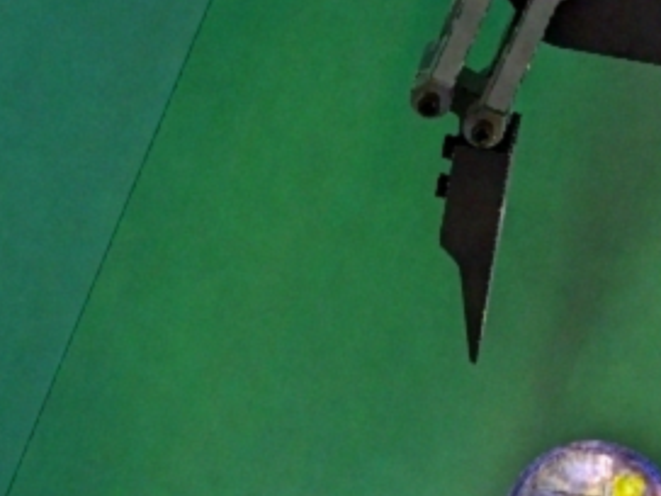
Tell me the distance from the viewpoint to the point at (475, 83).
1.34m
Tell me the distance from the viewpoint to the point at (557, 453).
1.40m
Tell me the distance from the viewpoint to the point at (594, 489).
1.40m
Tell me the distance from the viewpoint to the point at (484, 113).
1.33m
Tell me the distance from the viewpoint to the point at (586, 15).
1.32m
Tell me the distance from the viewpoint to the point at (450, 27).
1.32m
How far away from the viewer does the point at (450, 49) sit?
1.32m
